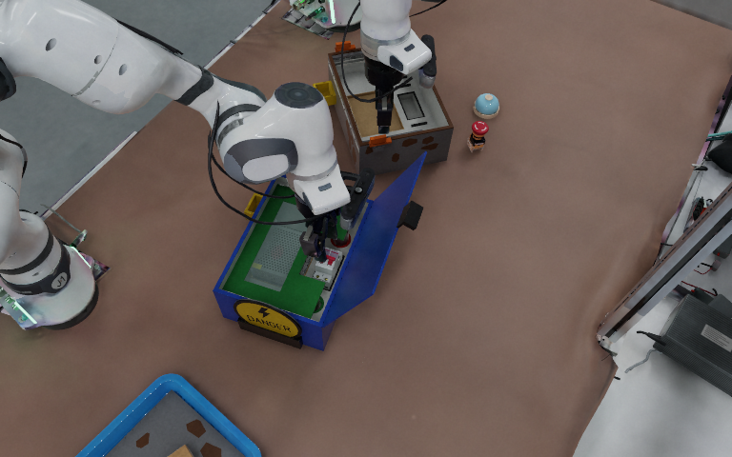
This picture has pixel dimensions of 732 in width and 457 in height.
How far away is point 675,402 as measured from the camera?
1224 mm

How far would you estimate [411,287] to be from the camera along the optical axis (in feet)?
4.380

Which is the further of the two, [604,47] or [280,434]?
[604,47]

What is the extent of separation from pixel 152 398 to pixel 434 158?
809mm

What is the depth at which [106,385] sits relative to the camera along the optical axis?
1.206 m

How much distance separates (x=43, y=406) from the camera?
1.181 m

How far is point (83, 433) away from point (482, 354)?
0.772 meters

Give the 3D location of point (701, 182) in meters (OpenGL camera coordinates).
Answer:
(0.809, 0.112, -1.515)

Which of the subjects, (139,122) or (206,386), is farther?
(139,122)

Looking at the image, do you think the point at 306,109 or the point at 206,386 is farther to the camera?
the point at 206,386

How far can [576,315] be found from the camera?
1.300 meters

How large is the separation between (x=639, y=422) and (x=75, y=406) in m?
1.071

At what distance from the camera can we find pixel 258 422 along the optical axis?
117.6cm

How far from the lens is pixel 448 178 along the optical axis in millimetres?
1491

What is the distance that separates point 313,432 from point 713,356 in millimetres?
779

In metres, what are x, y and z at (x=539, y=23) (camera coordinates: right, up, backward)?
(0.498, 0.588, -1.796)

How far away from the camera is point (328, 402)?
3.934ft
